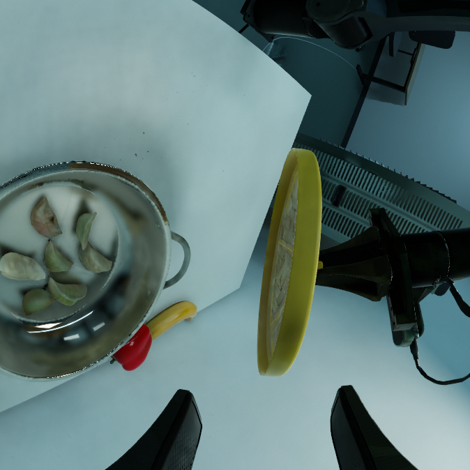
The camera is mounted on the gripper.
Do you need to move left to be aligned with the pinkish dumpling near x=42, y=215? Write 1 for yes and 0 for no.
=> 1
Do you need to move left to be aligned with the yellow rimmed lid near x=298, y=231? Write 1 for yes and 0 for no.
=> 0
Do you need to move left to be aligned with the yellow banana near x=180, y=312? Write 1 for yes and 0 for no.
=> 1
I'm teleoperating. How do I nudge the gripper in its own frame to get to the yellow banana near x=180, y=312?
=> left by 18.6 cm, down by 20.6 cm, forward by 35.2 cm
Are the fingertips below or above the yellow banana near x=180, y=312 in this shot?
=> below
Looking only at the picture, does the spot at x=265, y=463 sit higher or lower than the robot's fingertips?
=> lower
